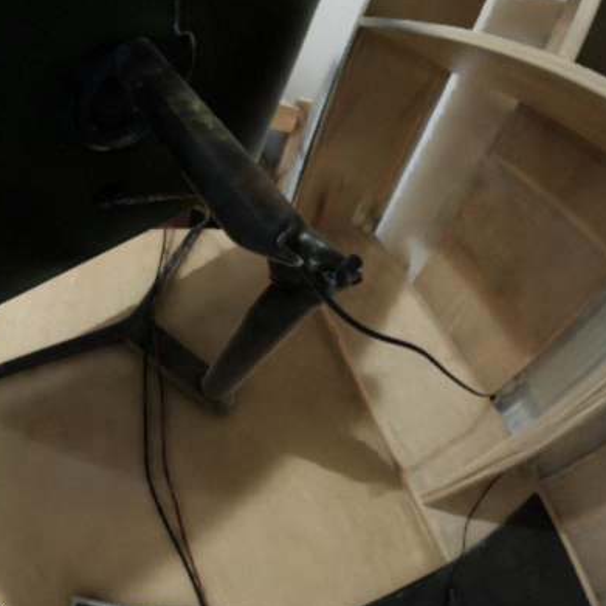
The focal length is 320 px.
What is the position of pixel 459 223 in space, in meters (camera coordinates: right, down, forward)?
(0.302, -0.153, 0.546)

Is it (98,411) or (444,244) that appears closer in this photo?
(98,411)

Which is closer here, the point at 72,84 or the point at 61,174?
the point at 72,84

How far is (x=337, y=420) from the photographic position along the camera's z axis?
16.51 inches

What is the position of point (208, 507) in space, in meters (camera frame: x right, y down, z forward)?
(-0.110, 0.229, 0.294)

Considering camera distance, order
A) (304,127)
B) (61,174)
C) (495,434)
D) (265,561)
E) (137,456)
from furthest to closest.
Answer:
1. (304,127)
2. (495,434)
3. (137,456)
4. (265,561)
5. (61,174)

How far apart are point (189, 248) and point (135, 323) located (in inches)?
8.21

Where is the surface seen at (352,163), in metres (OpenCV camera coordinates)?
(0.102, -0.296, 0.619)

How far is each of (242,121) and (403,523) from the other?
58.9cm

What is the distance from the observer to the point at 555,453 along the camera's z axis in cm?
38.1

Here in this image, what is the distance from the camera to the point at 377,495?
13.84 inches

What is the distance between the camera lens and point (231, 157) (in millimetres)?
187

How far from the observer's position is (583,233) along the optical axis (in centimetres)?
32.2

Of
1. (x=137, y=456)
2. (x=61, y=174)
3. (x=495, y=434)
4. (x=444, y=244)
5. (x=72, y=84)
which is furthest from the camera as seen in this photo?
(x=444, y=244)

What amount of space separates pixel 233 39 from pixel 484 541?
70.3 centimetres

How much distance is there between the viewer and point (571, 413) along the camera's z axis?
177 millimetres

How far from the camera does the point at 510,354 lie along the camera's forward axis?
45.7cm

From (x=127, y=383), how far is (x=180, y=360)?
0.08 meters

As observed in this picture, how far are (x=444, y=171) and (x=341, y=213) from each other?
256mm

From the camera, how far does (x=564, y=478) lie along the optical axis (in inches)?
13.17

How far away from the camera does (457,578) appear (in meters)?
0.26

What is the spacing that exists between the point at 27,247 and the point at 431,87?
0.73 m

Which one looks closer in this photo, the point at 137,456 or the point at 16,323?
the point at 137,456
